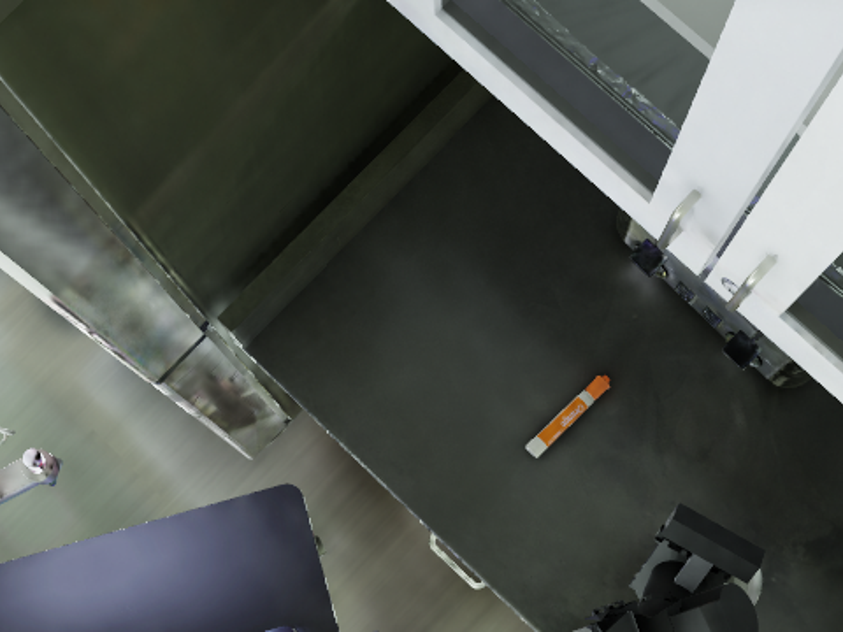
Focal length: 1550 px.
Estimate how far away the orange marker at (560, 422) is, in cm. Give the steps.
Real size: about 9.2 cm
Edges: (530, 452), (590, 394)
Size in pixels = sqrt((590 - 530)^2 + (452 - 394)^2) = 83 px
Depth = focal length * real size / size in pixels = 1550 * 9.2 / 83 = 171.8 cm
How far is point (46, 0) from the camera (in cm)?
94.8
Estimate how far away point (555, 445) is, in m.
1.733
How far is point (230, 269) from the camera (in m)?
1.663
